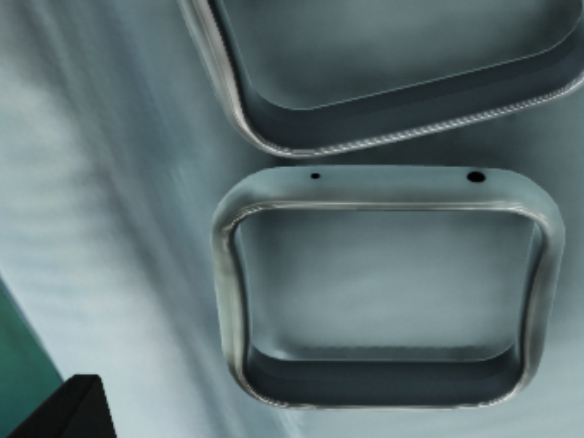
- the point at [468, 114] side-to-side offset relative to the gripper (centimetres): right by 1
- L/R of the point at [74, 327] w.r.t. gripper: left
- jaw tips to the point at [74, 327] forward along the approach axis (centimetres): 4
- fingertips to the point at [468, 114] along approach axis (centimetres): 2
